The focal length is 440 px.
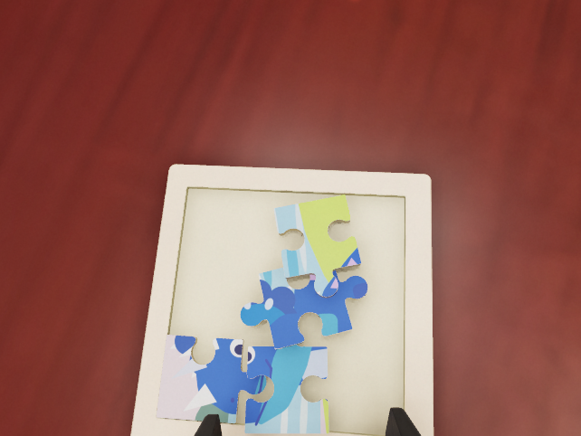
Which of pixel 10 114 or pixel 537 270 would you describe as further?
pixel 10 114

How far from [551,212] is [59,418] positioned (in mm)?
208

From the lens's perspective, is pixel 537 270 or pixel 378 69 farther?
pixel 378 69

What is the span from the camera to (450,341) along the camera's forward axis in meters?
0.163

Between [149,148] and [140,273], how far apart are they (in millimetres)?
55

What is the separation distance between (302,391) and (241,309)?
0.038 metres

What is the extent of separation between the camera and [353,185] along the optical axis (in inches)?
6.94

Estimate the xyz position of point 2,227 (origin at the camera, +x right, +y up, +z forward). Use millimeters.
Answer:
(-123, -4, 189)

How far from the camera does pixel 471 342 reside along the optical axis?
0.534 ft

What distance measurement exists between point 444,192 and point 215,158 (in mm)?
98

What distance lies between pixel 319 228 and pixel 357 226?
0.016m

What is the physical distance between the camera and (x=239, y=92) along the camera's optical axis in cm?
19.8

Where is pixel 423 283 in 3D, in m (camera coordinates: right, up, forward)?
(0.050, -0.025, 0.164)

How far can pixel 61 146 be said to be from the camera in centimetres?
19.7

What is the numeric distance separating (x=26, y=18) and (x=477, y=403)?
0.865ft

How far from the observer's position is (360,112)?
0.627 ft

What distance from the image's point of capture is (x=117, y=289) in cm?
17.8

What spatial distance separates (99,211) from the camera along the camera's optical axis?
0.187m

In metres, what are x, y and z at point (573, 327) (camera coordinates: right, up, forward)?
(0.106, -0.041, 0.162)

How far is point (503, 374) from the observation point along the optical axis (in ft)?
0.522
